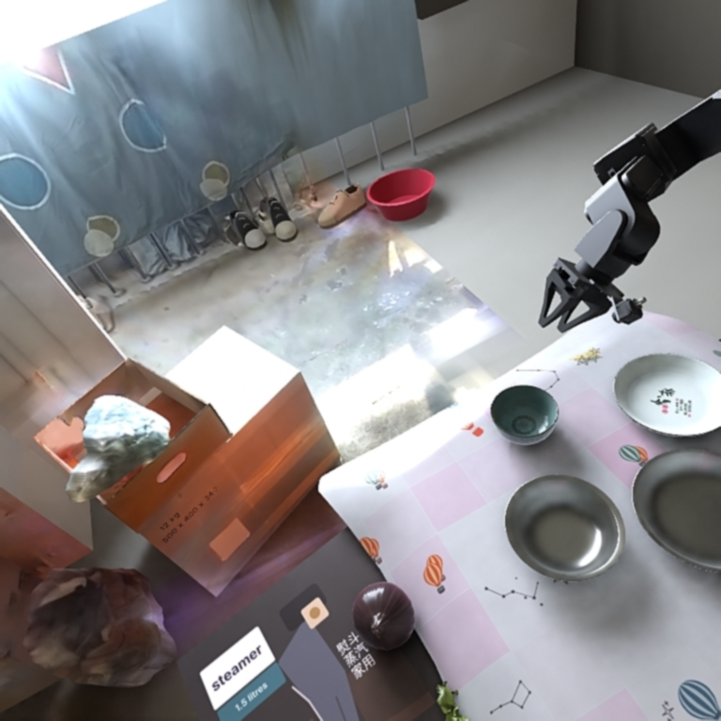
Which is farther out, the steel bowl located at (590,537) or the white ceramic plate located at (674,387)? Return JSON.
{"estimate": "white ceramic plate"}
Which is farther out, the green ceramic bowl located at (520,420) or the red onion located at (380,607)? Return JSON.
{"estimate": "green ceramic bowl"}
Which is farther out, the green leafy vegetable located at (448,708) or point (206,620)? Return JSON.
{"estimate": "point (206,620)"}
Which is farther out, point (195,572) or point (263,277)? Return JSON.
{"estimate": "point (263,277)"}
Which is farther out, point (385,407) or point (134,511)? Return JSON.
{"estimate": "point (385,407)"}
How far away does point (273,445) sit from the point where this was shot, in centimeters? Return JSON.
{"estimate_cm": 129.1}
